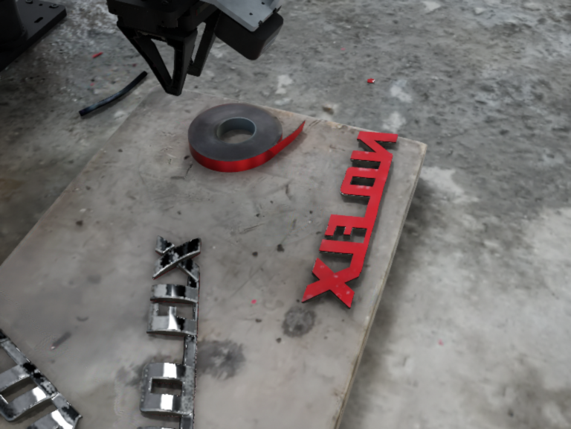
1. How wide do my fingers need to spread to hold the tape roll?
10.1 cm
2. Not the pixel distance, the real one: how far is the red letter word at [327, 281] from the tape roll at [267, 122]?
19.9 cm
